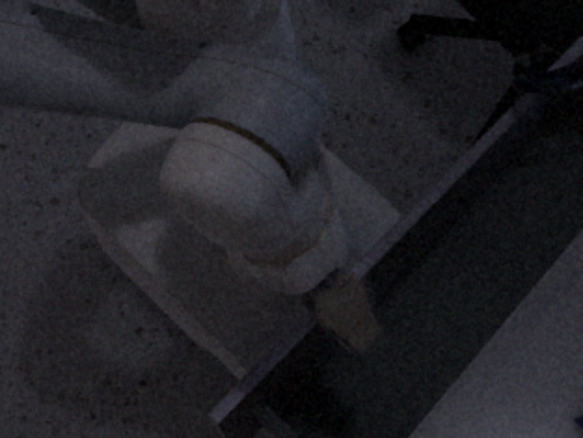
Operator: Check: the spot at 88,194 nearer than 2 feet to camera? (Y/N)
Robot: N
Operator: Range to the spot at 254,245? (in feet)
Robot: 2.2 feet from the camera.
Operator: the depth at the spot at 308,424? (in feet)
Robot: Roughly 3.7 feet.
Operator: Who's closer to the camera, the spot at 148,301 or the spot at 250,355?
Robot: The nearer one is the spot at 250,355.
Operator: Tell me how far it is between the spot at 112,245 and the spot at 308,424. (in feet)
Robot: Estimated: 2.1 feet.
